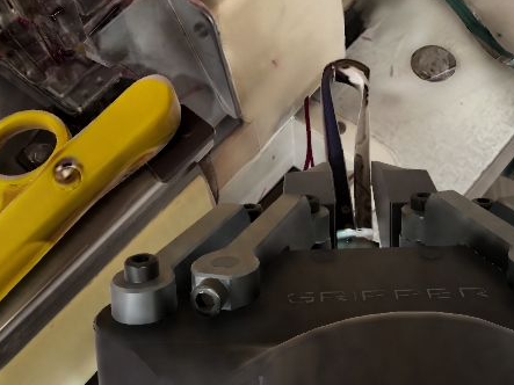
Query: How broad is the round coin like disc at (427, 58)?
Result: 0.9 inches
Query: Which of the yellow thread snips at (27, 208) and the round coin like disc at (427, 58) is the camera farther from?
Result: The round coin like disc
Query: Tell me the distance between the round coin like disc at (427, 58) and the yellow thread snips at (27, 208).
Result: 8.4 inches
